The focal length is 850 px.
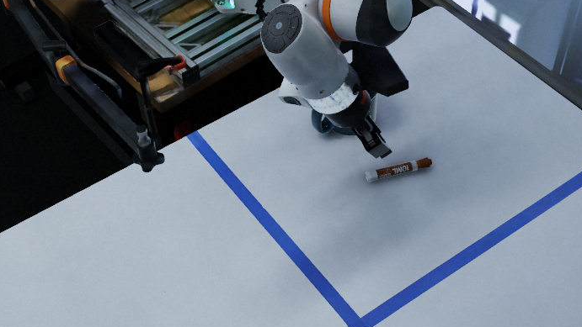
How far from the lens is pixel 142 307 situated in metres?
1.344

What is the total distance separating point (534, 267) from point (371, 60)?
1.400 ft

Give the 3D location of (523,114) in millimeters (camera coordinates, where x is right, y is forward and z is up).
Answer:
(434, 1586, 91)

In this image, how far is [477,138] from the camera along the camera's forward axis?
1552 mm

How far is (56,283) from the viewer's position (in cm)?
137.9

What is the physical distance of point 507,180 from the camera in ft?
4.872

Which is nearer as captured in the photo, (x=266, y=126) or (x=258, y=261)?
(x=258, y=261)

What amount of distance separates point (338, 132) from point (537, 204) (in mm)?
376

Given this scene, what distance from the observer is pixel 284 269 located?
1381 mm

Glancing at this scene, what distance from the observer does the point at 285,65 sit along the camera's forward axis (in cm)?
118.7

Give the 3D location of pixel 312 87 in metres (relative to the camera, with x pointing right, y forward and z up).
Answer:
(0.030, 1.232, 0.111)

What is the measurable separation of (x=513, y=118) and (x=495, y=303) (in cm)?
40.5

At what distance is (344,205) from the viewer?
57.54 inches

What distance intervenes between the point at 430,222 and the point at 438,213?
24 mm

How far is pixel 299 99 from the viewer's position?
1.298 metres

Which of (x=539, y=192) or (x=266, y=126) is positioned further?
(x=266, y=126)

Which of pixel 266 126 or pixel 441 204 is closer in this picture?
pixel 441 204
